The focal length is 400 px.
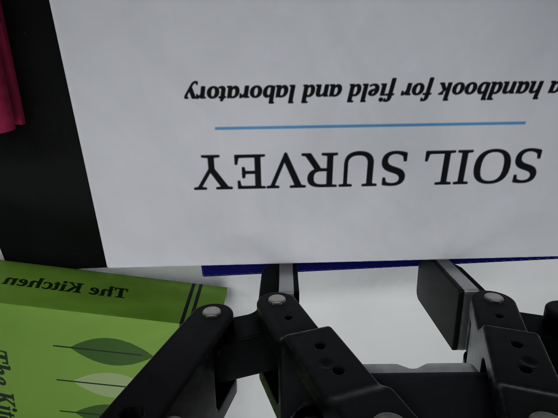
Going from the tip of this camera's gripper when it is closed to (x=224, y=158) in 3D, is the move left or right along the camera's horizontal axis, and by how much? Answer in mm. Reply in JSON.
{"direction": "left", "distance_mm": 49}

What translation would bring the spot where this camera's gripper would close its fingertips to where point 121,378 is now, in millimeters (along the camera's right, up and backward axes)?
(-135, -85, -97)

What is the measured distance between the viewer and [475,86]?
11.7 cm

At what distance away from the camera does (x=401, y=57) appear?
11.3cm

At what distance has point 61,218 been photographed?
0.860 ft

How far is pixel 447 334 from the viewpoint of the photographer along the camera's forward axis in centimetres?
13.6

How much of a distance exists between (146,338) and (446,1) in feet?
0.77

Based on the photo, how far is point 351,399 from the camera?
0.07m

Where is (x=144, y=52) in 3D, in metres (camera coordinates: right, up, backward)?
(-0.037, 0.043, -0.111)

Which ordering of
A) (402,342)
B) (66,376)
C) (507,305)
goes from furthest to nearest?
1. (402,342)
2. (66,376)
3. (507,305)

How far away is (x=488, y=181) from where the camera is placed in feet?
0.42

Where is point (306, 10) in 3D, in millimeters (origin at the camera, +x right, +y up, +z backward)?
(7, 53, -107)

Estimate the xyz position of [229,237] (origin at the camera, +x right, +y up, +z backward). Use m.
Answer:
(-0.017, -0.009, -0.135)

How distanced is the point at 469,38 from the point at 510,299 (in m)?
0.07

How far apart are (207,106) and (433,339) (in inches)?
10.64

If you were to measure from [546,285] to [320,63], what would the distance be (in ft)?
0.88

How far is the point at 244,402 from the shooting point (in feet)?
1.10

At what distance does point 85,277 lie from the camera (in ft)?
0.88

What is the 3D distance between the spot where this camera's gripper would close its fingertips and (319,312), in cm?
14.2

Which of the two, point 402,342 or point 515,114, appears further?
point 402,342

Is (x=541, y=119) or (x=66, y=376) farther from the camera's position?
(x=66, y=376)

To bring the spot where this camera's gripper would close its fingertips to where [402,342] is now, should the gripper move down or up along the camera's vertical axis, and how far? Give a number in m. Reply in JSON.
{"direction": "down", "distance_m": 0.077}

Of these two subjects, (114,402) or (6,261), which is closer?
(114,402)

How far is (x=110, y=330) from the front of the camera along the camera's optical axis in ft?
0.81

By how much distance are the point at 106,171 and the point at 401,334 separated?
25.7 centimetres

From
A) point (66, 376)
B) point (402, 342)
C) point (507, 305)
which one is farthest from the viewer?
point (402, 342)
